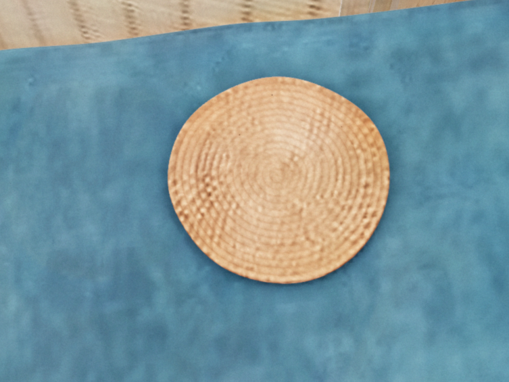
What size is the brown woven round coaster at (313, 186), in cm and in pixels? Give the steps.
Physical size ≈ 15.1 cm
Opposite edges: (173, 145), (382, 214)
Size in the image = sqrt((382 - 173)^2 + (214 - 145)^2) = 220 px
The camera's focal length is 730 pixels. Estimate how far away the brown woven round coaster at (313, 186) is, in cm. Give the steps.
Depth = focal length * physical size / size in the image = 730 * 15.1 / 220 = 50.1 cm
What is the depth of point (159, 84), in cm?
54.6
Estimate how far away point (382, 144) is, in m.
0.51
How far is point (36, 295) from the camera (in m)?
0.49
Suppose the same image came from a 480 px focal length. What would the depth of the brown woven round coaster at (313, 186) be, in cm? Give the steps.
Depth = focal length * physical size / size in the image = 480 * 15.1 / 220 = 32.9 cm
